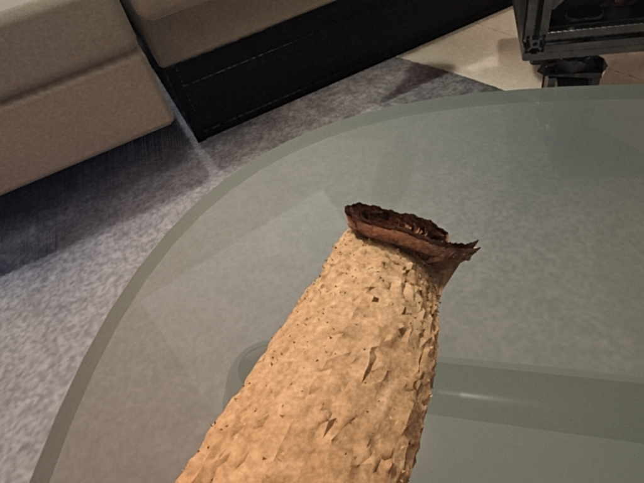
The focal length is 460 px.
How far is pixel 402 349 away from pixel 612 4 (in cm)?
78.4

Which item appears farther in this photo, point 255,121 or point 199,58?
point 255,121

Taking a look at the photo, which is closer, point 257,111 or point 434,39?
point 257,111

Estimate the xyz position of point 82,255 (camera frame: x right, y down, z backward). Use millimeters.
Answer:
(-499, 28, -956)

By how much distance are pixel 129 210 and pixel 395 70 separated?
2.552 feet

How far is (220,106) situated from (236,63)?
0.368 ft

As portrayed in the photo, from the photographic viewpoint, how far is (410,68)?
48.76 inches

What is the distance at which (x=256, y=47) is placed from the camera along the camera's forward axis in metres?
1.114

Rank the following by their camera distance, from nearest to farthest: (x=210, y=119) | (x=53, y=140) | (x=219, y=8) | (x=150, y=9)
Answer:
1. (x=150, y=9)
2. (x=53, y=140)
3. (x=219, y=8)
4. (x=210, y=119)

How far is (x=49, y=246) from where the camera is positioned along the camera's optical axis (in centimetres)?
99.9

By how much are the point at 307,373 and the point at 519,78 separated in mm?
1141

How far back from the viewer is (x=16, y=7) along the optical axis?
2.683ft

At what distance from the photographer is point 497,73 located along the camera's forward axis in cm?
114.8

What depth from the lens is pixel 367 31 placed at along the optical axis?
1.222m

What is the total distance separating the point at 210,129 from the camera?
117.6 centimetres

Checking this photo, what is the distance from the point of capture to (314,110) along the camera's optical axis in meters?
1.184

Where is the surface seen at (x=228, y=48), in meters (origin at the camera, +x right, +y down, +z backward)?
(-0.221, -0.457, -1.086)

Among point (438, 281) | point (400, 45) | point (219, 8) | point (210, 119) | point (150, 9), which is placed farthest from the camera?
point (400, 45)

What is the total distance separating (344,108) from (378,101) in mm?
87

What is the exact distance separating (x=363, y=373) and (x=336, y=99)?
1.103 m

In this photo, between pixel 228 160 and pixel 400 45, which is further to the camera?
pixel 400 45

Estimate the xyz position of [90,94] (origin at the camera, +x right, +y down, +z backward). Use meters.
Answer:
(-0.472, -0.300, -0.936)

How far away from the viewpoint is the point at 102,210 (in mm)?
1056
